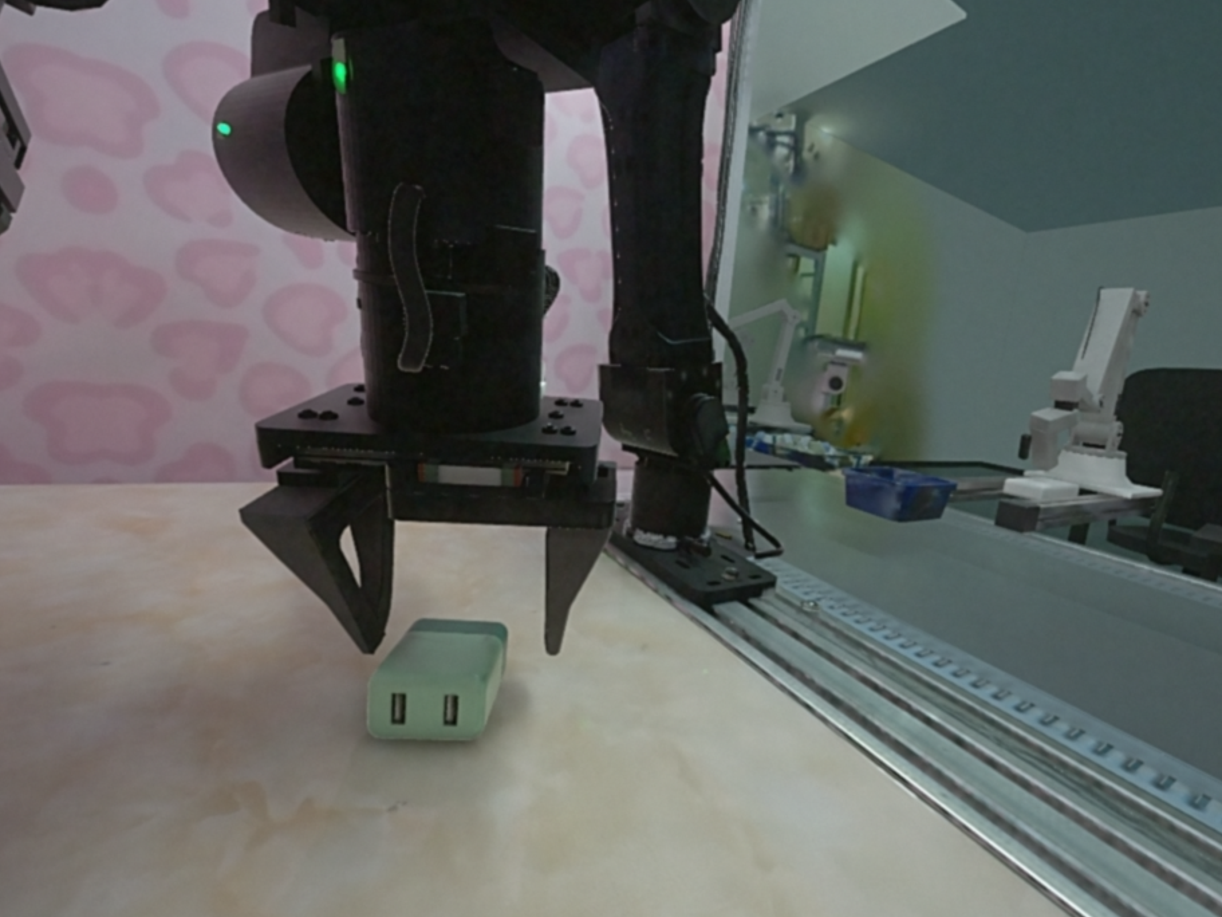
How far are the blue crate located at (x=901, y=488) and the green plug located at (x=448, y=687) from each other in inches? Number only.

20.5

Please work out how wide the green plug located at (x=448, y=687) is. Use inches. Number only.

2.0

depth from camera for the blue crate located at (x=901, y=488)
Use inches. Number only.

23.5

